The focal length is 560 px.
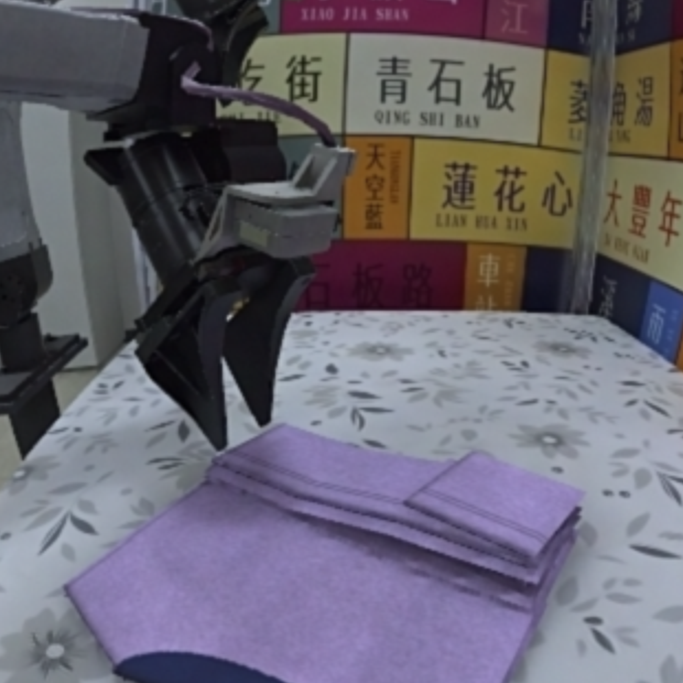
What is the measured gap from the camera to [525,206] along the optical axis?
0.874 metres

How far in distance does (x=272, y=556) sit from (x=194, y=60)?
308 millimetres

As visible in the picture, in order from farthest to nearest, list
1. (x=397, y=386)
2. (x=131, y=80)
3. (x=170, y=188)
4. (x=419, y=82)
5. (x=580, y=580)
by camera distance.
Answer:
1. (x=419, y=82)
2. (x=397, y=386)
3. (x=170, y=188)
4. (x=131, y=80)
5. (x=580, y=580)

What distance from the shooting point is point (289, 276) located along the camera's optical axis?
354 mm

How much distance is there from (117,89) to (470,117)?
653mm

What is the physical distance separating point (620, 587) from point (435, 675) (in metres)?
0.132

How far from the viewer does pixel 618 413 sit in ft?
1.599

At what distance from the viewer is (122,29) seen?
0.289 meters

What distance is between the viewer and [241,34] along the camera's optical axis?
63.1 centimetres

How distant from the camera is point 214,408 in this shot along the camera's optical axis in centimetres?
35.4

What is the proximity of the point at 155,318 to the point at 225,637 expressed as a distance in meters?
0.199

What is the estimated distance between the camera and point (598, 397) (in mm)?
521

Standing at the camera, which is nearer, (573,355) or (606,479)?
(606,479)

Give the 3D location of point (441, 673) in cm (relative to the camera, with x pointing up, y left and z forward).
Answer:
(-14.6, -4.2, 21.6)

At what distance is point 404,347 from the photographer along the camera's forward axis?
2.195ft

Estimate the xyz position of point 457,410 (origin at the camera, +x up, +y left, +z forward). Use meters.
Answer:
(-0.062, -0.104, 0.497)

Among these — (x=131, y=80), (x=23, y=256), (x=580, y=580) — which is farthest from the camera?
(x=23, y=256)

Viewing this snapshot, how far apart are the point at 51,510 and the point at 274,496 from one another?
179 millimetres

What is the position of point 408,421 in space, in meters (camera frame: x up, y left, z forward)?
(-0.069, -0.058, 0.478)

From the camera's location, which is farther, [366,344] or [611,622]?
[366,344]

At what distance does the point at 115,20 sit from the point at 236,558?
1.064 feet

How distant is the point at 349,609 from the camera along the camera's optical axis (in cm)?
26.0
